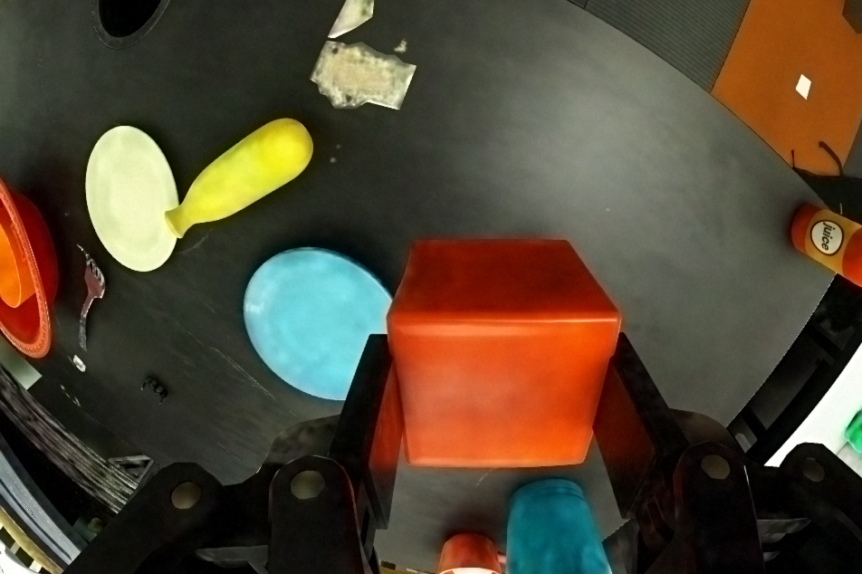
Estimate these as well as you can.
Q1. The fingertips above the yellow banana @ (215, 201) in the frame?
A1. No

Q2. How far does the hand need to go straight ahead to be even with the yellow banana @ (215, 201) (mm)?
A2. 89 millimetres

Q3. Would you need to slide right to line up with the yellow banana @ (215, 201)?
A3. No

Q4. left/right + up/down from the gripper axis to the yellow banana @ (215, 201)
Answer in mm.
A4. Left: 130 millimetres / up: 21 millimetres

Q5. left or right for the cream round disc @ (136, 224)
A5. Left

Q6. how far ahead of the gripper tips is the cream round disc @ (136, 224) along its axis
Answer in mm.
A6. 117 millimetres

